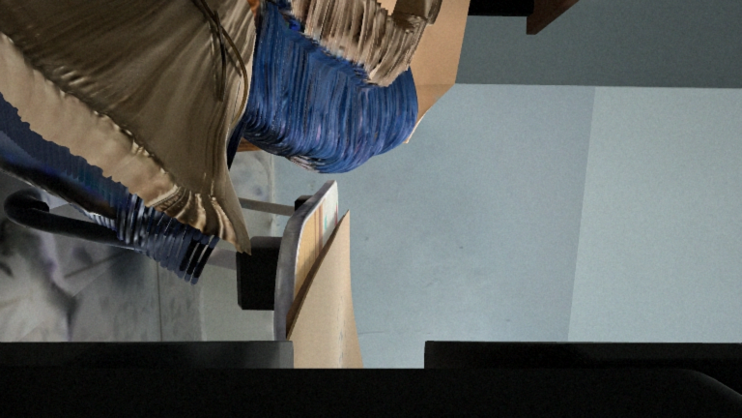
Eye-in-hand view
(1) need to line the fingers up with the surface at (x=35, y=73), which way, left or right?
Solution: Left.
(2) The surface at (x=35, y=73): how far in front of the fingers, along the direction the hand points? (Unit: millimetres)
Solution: 115 millimetres.
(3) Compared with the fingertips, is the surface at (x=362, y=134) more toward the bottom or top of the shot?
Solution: Top.
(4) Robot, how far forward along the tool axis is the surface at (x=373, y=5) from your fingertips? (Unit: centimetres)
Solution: 31.4 centimetres.
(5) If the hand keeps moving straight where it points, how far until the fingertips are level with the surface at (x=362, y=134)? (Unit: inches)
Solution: 15.6 inches.
